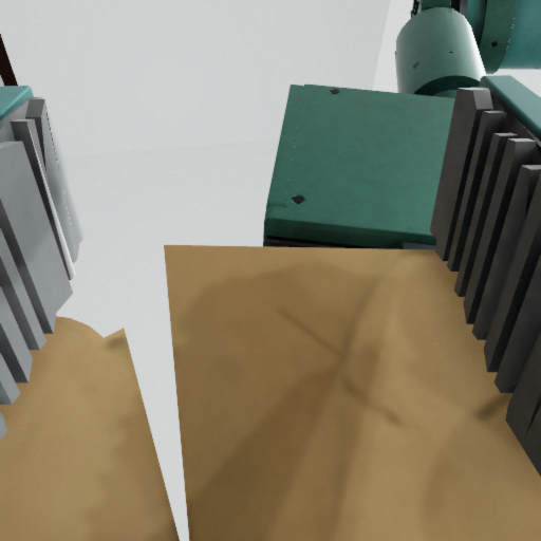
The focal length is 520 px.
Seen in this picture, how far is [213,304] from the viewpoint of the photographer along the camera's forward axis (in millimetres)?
86

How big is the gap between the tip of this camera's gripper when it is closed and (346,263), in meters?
0.03

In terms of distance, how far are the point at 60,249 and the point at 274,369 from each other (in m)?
0.04

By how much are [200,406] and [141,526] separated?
1.8 cm

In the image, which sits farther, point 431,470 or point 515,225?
point 431,470

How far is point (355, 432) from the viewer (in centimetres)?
7.7

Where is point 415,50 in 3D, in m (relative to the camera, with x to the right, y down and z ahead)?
(0.074, -0.112, 0.265)

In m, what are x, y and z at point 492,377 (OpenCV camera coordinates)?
(0.035, 0.017, 0.082)

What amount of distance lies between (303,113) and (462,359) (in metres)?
0.15

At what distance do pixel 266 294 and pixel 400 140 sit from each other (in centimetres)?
13.2

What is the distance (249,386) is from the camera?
80 millimetres

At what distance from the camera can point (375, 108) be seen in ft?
0.69

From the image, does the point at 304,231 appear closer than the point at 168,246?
No

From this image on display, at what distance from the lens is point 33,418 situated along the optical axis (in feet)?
0.25

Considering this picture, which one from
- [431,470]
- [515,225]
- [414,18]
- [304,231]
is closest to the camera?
[515,225]

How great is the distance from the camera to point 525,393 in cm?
5.1

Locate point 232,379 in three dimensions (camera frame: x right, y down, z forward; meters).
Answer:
(-0.006, 0.017, 0.080)

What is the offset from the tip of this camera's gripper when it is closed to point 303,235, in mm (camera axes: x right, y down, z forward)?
(13, 4, 93)

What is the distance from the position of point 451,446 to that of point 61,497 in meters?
0.06

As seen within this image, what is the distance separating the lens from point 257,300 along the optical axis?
87 mm

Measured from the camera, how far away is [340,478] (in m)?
0.07

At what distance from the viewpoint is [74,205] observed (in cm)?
7.9

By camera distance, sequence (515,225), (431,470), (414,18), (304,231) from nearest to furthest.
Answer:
(515,225), (431,470), (304,231), (414,18)

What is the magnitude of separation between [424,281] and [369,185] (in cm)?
9.4

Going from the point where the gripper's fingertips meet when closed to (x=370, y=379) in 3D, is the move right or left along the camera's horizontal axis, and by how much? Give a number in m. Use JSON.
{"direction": "right", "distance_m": 0.017}

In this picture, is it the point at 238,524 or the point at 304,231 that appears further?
the point at 304,231

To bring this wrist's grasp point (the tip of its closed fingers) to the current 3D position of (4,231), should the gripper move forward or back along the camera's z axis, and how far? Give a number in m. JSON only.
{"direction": "back", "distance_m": 0.020}
